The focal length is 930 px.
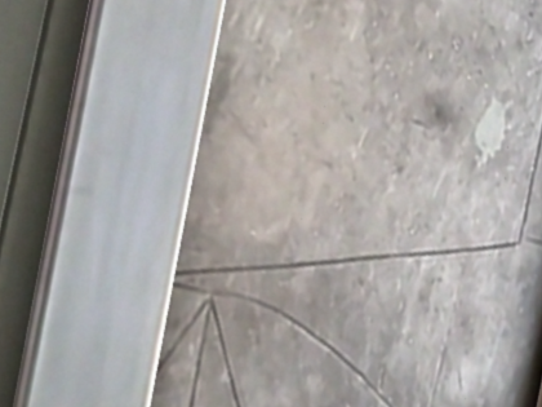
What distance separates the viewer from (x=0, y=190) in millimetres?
250

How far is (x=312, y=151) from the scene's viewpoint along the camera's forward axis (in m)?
0.339

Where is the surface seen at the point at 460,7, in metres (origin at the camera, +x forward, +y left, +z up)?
(0.382, -0.070, 0.073)

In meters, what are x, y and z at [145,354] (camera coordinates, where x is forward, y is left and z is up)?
(0.263, 0.036, -0.043)

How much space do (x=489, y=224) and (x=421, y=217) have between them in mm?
37

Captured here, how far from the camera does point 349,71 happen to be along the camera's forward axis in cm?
34.9

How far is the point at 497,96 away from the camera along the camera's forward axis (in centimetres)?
39.3

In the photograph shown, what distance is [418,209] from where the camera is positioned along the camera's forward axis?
1.209ft

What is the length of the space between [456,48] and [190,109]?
0.144 m

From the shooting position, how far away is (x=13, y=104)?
0.830ft

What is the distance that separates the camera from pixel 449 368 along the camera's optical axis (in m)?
0.377

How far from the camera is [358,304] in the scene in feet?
1.150

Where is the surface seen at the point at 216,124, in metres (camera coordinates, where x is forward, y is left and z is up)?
(0.316, 0.019, 0.026)

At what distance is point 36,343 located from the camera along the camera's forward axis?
0.245 metres
